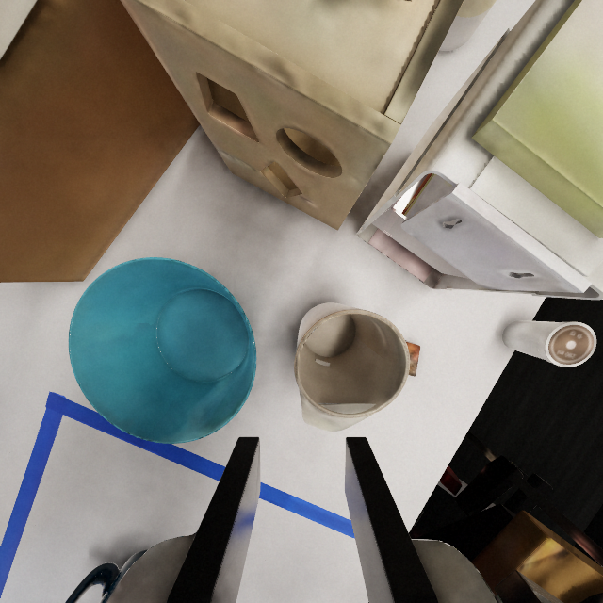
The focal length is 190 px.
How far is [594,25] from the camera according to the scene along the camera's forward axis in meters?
0.07

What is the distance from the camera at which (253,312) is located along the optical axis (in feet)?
0.78

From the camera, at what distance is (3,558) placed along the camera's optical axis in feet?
0.92

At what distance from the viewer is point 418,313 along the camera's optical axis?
0.23 metres

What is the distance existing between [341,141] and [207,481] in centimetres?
39.9

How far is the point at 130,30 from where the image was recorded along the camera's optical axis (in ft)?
0.43

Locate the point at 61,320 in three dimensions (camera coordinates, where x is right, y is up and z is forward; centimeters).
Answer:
(-30.7, -2.5, 24.3)

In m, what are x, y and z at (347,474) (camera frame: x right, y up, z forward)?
(0.016, -0.059, 0.065)

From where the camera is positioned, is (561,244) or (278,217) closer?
(561,244)

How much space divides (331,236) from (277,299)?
10.0 cm

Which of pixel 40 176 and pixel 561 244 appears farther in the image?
pixel 40 176

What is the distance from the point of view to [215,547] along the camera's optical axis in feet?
0.12

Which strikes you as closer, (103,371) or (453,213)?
(453,213)

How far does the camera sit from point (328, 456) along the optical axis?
25.5 centimetres

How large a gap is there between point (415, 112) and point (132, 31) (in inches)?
10.25

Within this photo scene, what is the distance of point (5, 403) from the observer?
256 millimetres

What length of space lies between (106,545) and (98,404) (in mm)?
283
